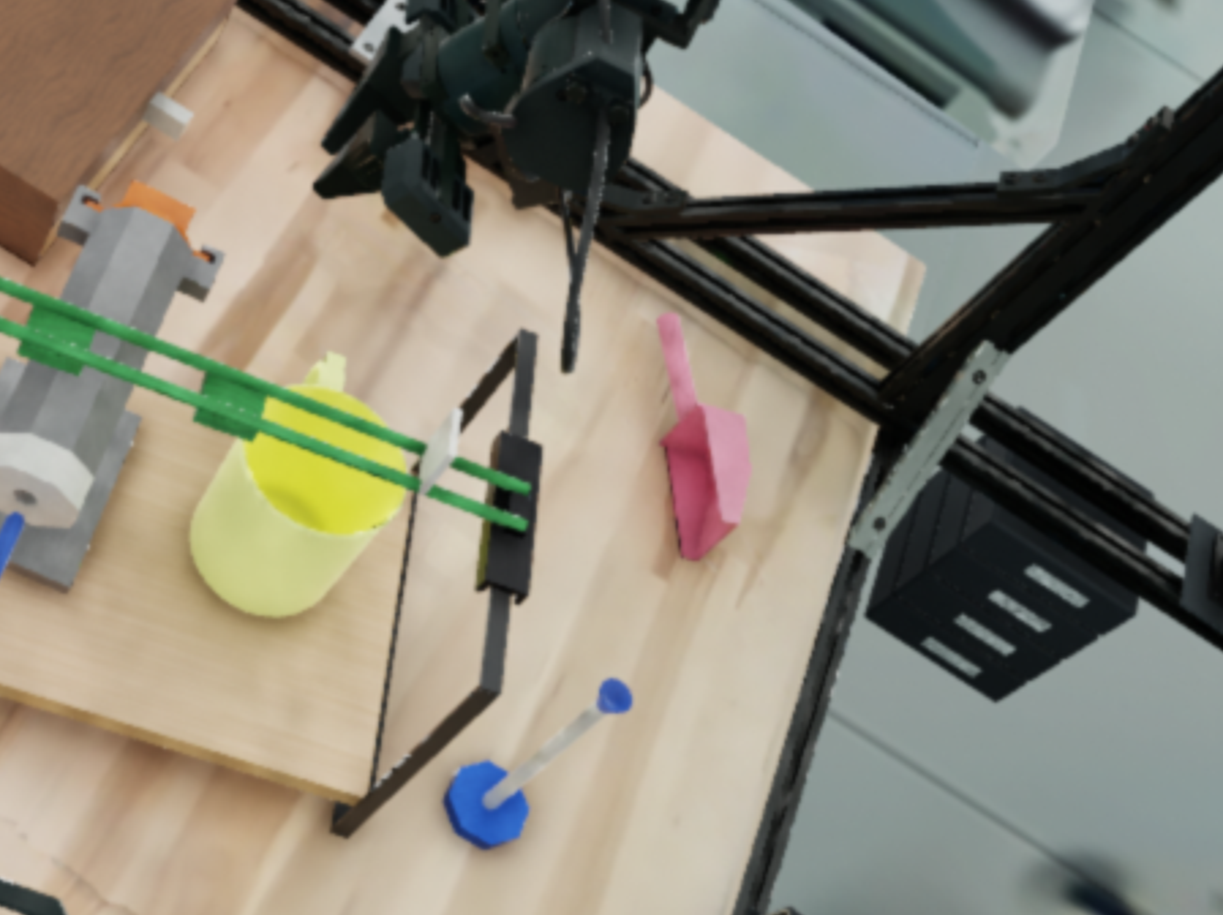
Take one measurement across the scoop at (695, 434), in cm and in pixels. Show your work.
Physical span ~ 5.6 cm
Edges: (659, 439), (746, 428)
Span in the image = sqrt((746 - 659)**2 + (439 - 428)**2) = 88 px
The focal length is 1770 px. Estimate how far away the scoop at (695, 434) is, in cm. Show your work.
Depth = focal length * physical span / span in the image = 1770 * 5.6 / 88 = 112.6 cm
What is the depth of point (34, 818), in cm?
83.0
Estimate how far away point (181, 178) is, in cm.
108.7
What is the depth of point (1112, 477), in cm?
124.0
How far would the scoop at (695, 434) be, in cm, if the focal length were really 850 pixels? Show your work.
Depth = focal length * physical span / span in the image = 850 * 5.6 / 88 = 54.1 cm
